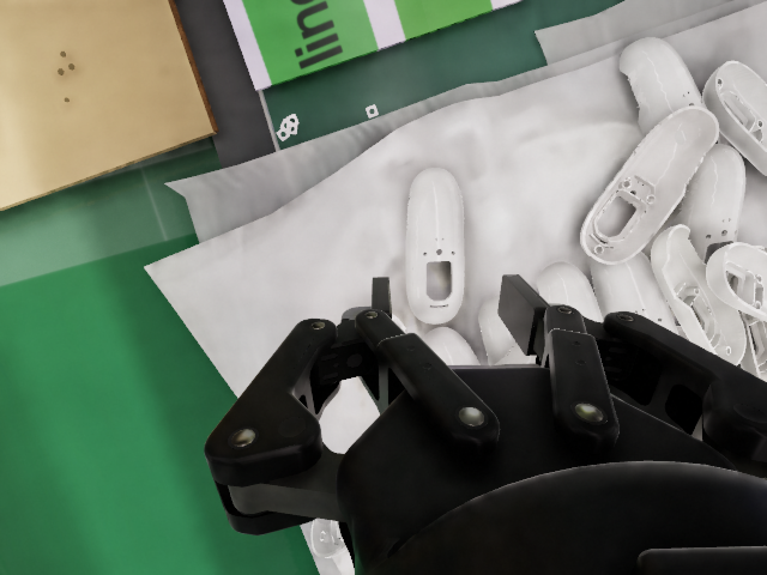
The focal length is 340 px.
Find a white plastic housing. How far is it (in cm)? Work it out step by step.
Position in the image: (664, 193)
Edges: (624, 165), (677, 204)
Size in pixels = √((677 - 624)² + (204 - 165)²) = 66 px
True size ≈ 3.8 cm
Distance = focal length · true size / size in pixels = 340 · 3.8 / 66 = 19.6 cm
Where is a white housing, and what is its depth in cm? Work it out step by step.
Position in the image: (434, 207)
Edges: (435, 167), (435, 324)
Size in pixels = 324 - 167 = 157 px
True size ≈ 9.7 cm
Distance = focal length · true size / size in pixels = 340 · 9.7 / 157 = 21.0 cm
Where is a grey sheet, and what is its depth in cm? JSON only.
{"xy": [593, 30], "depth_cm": 21.8}
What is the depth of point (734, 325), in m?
0.218
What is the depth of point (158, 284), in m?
0.213
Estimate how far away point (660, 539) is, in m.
0.033
